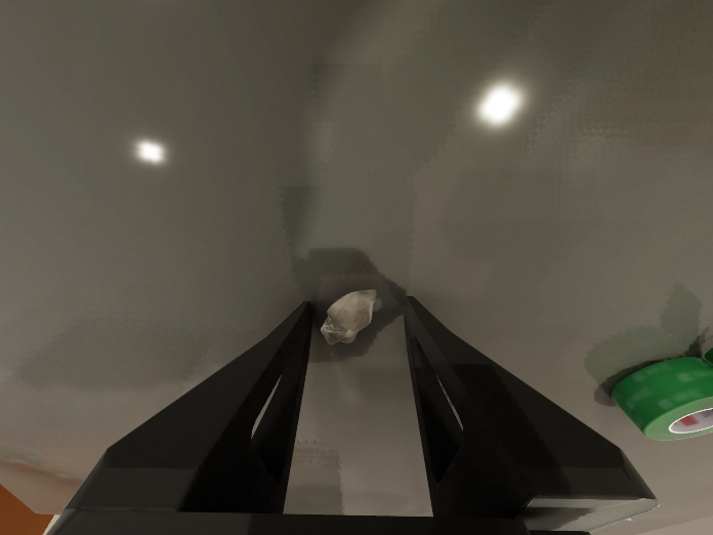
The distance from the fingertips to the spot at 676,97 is 12.7 cm.
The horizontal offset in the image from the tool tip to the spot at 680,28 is 8.6 cm to the right.
